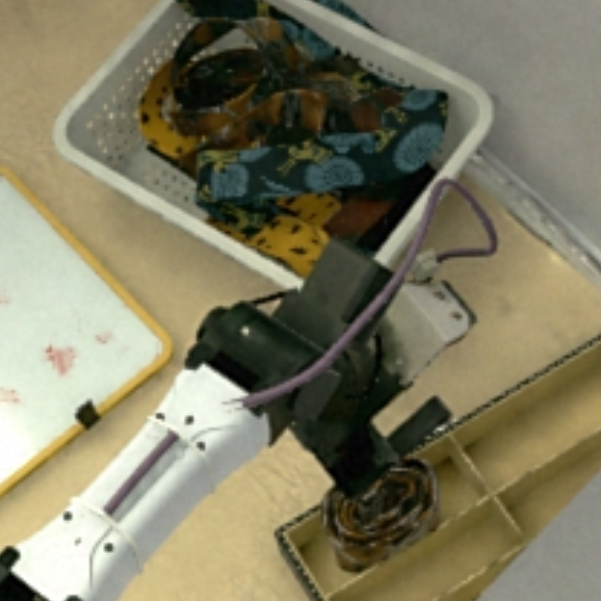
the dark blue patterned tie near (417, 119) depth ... 160 centimetres
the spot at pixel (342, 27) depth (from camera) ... 165 centimetres
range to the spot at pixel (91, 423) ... 159 centimetres
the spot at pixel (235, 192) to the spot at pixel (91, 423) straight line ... 24 centimetres
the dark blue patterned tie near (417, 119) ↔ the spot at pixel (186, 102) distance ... 25 centimetres
